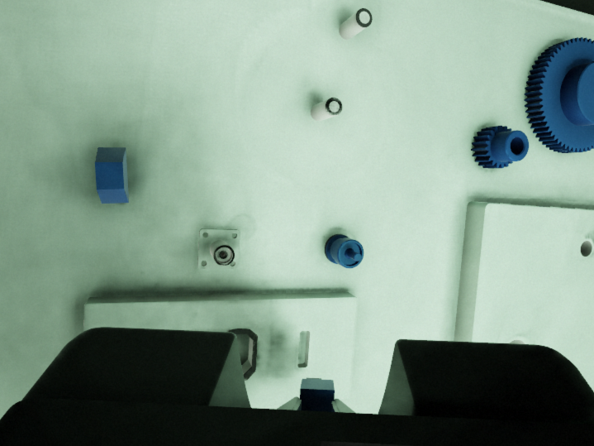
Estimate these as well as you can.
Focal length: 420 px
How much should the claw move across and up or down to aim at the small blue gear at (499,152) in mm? 89 mm to the right and 65 mm up
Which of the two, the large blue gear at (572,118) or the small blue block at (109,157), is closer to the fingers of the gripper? the small blue block
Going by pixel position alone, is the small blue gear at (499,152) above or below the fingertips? above
